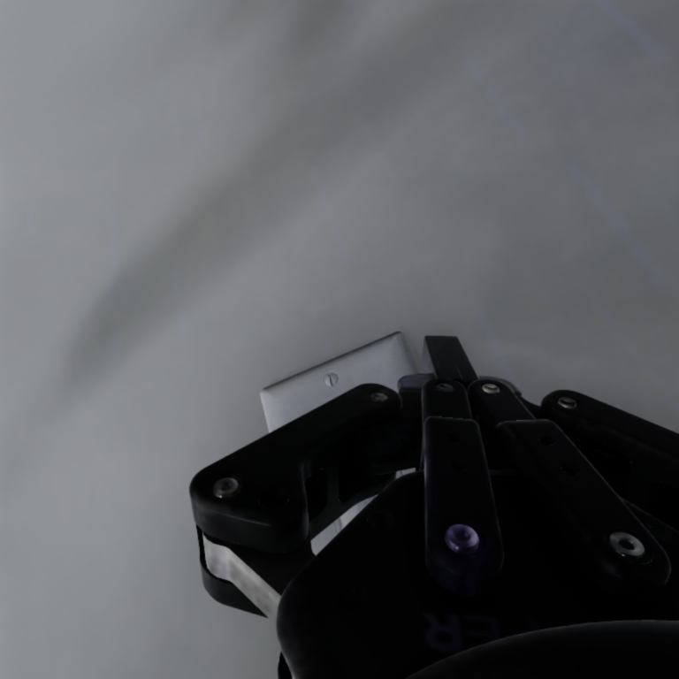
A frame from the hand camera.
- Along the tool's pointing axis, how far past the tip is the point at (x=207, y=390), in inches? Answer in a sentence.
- Along where the gripper points, the separation between its tips and the point at (x=207, y=390) is 2 in.
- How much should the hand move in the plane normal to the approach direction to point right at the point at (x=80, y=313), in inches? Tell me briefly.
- The gripper should go 8 in left and 1 in down.
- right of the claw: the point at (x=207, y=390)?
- no
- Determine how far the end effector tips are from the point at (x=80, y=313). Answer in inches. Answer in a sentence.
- Measured from the fingertips, the point at (x=80, y=313) is 9 in away.
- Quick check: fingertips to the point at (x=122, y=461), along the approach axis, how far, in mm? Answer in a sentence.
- The fingertips would come level with the point at (x=122, y=461) after a forward move of 41 mm.
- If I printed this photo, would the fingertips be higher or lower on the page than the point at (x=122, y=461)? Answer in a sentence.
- The fingertips are higher in the photo.
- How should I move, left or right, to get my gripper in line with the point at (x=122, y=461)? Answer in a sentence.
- With respect to the fingers, the point at (x=122, y=461) is located on the left.
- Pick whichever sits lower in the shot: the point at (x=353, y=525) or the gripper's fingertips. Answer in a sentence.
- In the shot, the point at (x=353, y=525) appears lower than the gripper's fingertips.
